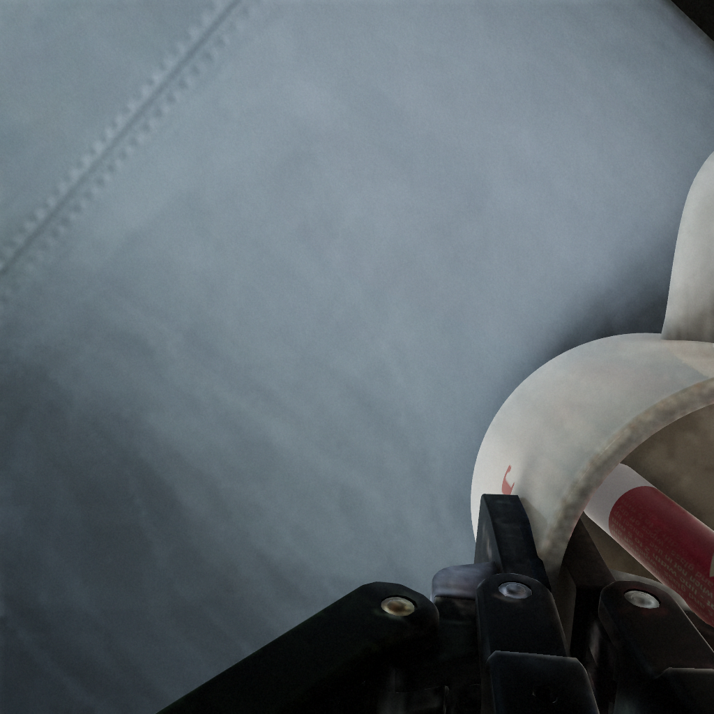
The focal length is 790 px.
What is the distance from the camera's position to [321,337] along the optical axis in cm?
26.1

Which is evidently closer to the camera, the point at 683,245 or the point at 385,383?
the point at 683,245

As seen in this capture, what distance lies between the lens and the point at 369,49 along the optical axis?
24.8 centimetres

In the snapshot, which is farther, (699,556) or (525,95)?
(525,95)

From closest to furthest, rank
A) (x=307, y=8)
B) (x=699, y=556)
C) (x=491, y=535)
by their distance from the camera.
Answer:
(x=491, y=535), (x=699, y=556), (x=307, y=8)

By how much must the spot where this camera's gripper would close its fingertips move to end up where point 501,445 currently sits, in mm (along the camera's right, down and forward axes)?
(3, -16, 36)

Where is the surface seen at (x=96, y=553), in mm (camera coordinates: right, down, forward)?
(-91, 68, 276)

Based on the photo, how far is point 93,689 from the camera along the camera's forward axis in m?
0.28

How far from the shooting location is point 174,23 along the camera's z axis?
0.780 ft

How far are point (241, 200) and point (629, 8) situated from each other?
5.45 inches

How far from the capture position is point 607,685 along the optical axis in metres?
0.12

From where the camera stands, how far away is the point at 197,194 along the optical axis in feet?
0.83

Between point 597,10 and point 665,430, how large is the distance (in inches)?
5.28

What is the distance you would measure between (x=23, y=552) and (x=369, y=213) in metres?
0.17

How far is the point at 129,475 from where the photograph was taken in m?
0.27

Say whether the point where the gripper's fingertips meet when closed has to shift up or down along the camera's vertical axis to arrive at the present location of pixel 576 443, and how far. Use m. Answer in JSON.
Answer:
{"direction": "up", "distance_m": 0.022}

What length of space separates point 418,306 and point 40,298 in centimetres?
12.3

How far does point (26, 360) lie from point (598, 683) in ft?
0.69

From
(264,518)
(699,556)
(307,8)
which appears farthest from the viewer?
(264,518)

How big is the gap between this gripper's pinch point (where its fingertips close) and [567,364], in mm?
60

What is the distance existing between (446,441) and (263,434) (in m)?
0.06

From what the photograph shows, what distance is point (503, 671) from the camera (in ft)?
0.31

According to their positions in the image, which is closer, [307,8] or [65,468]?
[307,8]

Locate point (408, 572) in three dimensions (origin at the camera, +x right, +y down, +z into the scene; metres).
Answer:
(0.017, 0.072, 0.266)

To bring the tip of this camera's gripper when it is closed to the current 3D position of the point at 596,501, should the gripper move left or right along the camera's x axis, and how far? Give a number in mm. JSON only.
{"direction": "right", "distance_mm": 31}

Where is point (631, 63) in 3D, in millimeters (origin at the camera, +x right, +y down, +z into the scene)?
(87, -93, 253)

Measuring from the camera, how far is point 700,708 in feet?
0.30
